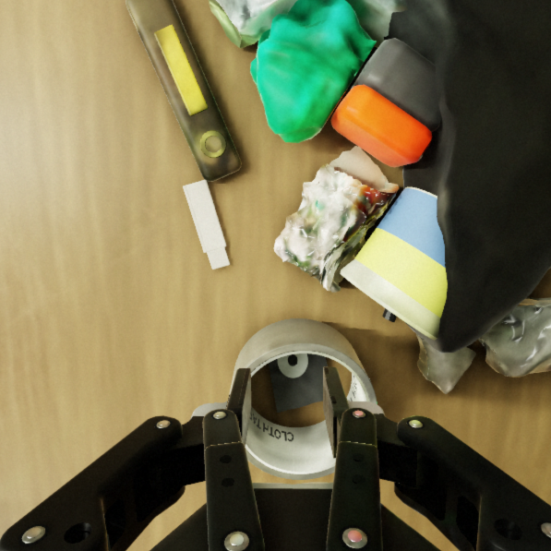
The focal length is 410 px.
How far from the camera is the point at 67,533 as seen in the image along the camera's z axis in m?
0.096

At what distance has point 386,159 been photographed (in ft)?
0.764

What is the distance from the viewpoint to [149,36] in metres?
0.232

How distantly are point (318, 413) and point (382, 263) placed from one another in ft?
0.428

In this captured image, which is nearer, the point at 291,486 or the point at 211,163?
the point at 291,486

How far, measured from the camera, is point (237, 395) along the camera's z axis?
0.161 meters

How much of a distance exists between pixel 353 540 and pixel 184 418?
0.224 m

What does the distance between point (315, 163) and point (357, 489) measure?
19.8 centimetres

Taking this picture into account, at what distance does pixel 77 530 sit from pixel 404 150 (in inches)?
7.80

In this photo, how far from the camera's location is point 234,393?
0.532 ft

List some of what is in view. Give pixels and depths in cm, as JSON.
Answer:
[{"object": "green toy", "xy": [289, 61], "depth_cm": 20.5}, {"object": "orange rounded block", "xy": [398, 89], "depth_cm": 19.9}, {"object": "grey tape roll", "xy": [302, 336], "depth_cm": 24.1}, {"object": "crumpled wrapper", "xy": [321, 252], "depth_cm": 24.5}]

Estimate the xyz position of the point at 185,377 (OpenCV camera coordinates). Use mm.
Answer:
(-62, 70, 284)

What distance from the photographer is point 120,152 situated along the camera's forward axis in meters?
0.254

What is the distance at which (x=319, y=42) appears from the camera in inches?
8.16

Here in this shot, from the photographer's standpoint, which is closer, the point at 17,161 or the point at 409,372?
the point at 17,161

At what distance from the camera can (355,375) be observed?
0.767 ft

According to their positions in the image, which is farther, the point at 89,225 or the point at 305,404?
the point at 305,404

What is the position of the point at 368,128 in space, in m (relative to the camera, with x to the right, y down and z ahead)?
(0.047, -0.073, 0.203)
